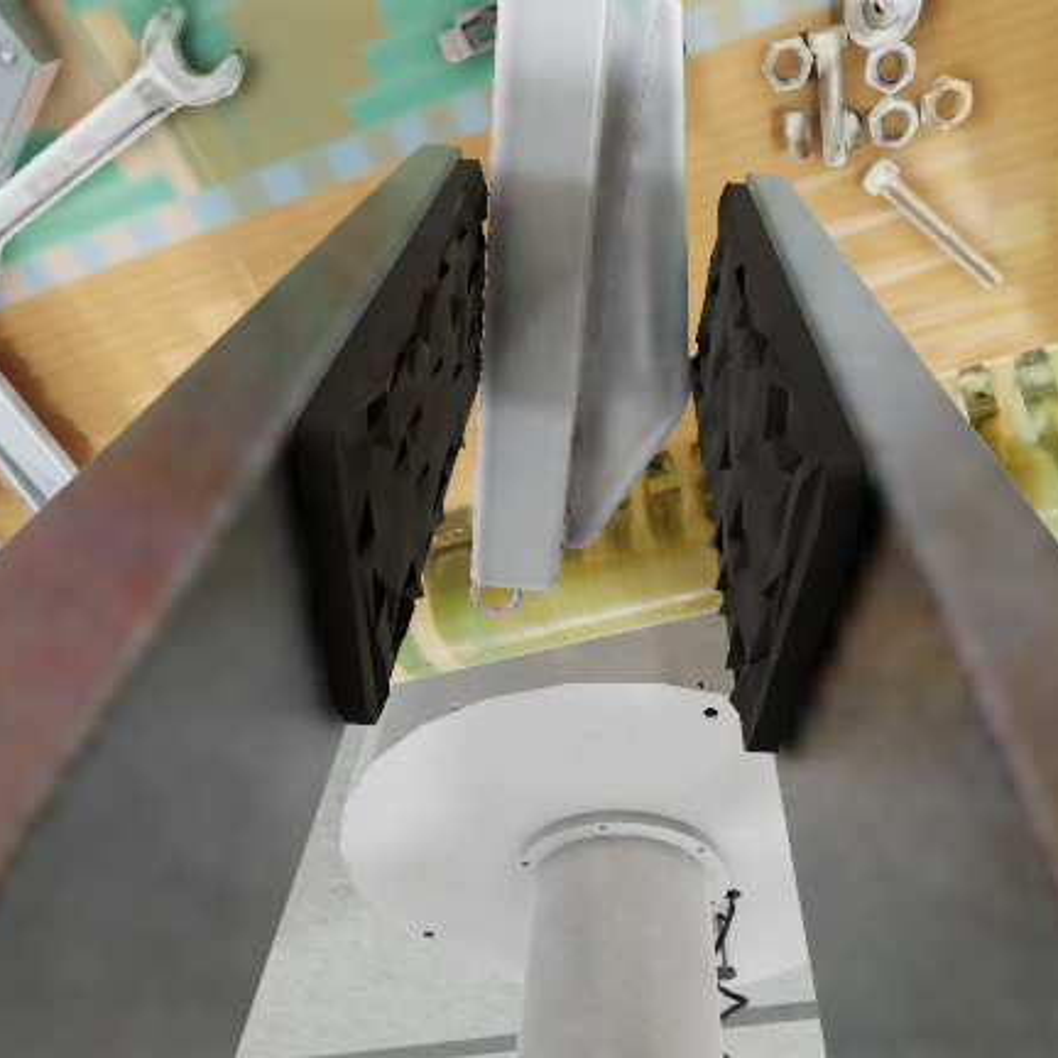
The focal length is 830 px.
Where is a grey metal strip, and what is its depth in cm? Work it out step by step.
Location: (542, 385)
Endpoints: (485, 302), (687, 312)
Span in the image = √((687 − 485)² + (312 − 302)²) = 202 px
Physical span ≈ 2.1 cm
Depth = focal length × physical span ÷ span in the image = 830 × 2.1 ÷ 202 = 8.6 cm
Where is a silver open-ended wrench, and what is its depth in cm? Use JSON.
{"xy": [79, 148], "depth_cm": 22.4}
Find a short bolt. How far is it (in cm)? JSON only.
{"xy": [829, 77], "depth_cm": 20.6}
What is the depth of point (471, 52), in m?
0.20
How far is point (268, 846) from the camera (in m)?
0.04
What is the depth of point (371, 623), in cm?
4.9
